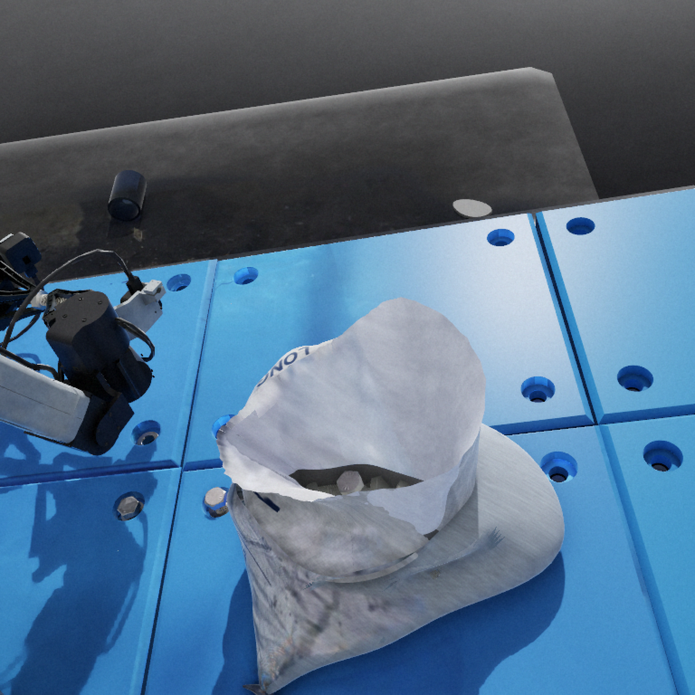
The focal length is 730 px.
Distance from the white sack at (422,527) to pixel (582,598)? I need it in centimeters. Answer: 18.8 centimeters
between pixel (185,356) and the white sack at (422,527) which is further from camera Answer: pixel (185,356)
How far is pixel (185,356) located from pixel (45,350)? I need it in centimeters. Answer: 23.2 centimeters
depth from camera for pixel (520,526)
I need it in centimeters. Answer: 68.7 centimeters
